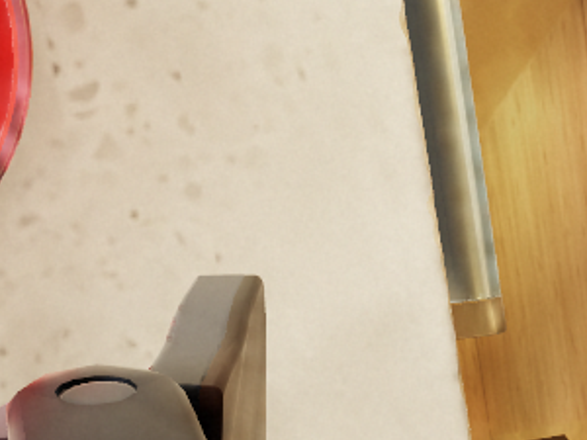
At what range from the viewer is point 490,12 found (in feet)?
3.643

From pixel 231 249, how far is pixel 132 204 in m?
0.017

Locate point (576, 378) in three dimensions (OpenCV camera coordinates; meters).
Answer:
(0.259, 0.145, 1.168)

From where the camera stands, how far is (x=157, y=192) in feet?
0.670

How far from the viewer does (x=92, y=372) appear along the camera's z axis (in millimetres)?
91

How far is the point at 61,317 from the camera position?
0.207m

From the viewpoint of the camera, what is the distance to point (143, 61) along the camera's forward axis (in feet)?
0.659

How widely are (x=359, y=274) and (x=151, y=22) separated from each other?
0.052 meters

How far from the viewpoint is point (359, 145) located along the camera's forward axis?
0.204 m

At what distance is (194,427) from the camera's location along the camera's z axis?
0.082m

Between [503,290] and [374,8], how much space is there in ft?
3.189

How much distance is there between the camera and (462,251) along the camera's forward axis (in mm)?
279

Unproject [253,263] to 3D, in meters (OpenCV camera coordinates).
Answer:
(-0.006, 0.007, 0.207)

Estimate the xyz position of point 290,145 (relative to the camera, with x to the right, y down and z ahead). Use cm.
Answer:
(0.0, -1.2, 20.4)

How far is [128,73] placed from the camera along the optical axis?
0.660 ft
